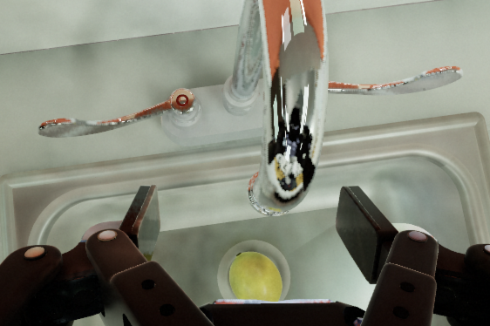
The end effector points straight at the faucet handle at (426, 77) after shifting 136 millimeters to the right and 36 millimeters up.
The faucet handle at (426, 77) lies ahead of the gripper tips, along the gripper axis, by 116 millimeters.
The up/down offset of the yellow lemon at (254, 266) from the tool axis, in the gripper's own frame, is 178 millimeters down.
The jaws are nearer to one of pixel (162, 171) and pixel (241, 95), namely pixel (241, 95).
